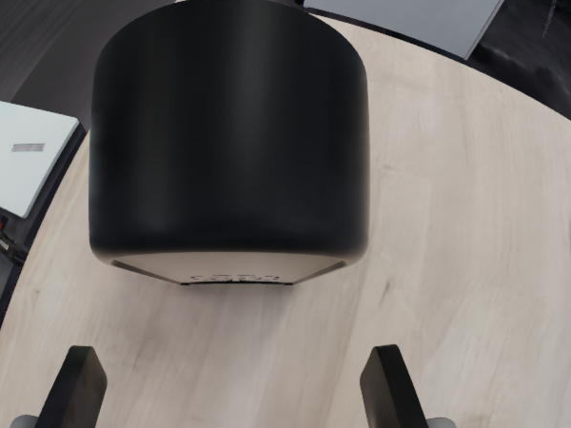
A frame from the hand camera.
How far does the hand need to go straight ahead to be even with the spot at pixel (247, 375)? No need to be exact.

2 in

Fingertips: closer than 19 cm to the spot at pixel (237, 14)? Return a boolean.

true

